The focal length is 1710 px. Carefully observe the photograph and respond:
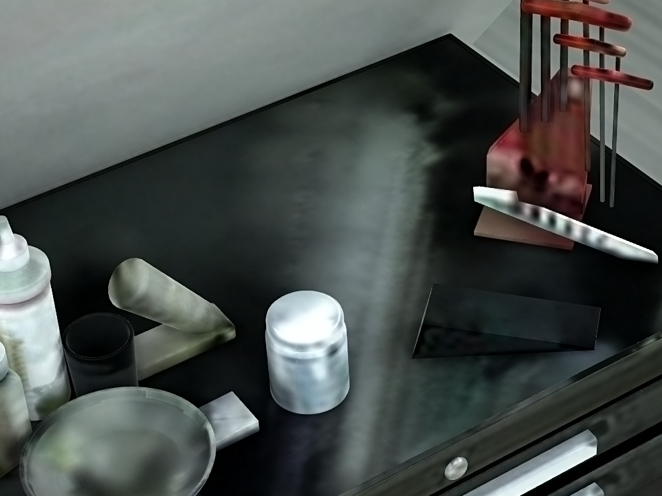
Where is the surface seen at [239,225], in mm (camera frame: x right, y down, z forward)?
(-80, -20, 1492)

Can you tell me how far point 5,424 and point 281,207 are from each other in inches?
14.38

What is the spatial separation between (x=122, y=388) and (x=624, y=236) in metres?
0.45

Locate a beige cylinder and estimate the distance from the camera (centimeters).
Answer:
(128, 292), 129.7 centimeters

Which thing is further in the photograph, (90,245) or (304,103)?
(304,103)

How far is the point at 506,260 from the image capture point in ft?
4.72

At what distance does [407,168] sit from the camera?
5.074 ft

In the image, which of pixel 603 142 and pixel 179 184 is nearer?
pixel 603 142

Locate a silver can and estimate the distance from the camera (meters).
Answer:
(299, 366), 1.271 meters

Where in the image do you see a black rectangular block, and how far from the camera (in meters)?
(542, 327), 1.350 meters

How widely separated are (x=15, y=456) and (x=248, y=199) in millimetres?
359

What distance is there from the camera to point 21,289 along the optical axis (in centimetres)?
123.0

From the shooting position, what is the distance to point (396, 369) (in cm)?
134.0

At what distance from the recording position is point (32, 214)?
59.75 inches

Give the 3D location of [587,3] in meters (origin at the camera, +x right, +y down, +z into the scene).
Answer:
(0.199, -0.190, 1.330)

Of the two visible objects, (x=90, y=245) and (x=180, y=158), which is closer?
(x=90, y=245)

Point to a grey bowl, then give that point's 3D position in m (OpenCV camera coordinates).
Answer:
(149, 443), at (-0.134, 0.145, 1.271)

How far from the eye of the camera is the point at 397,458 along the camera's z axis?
1.26m

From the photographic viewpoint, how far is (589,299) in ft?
4.57

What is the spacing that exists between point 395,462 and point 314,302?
5.28 inches

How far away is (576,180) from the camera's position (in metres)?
1.45
